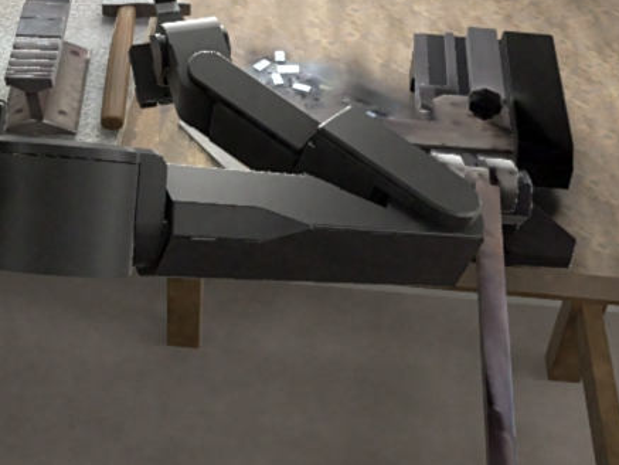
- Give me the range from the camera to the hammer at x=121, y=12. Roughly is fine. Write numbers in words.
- One hundred seventy-one centimetres
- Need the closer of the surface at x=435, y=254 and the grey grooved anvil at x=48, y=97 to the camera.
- The surface at x=435, y=254
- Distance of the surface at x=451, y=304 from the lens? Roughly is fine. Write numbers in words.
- Two hundred seventy-three centimetres
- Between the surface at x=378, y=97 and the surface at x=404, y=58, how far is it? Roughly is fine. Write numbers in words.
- Eleven centimetres
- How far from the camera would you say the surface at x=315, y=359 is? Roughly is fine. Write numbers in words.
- Two hundred fifty-eight centimetres
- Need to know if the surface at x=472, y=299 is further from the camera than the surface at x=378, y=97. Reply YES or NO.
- YES
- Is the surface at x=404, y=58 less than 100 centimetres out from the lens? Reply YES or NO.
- NO
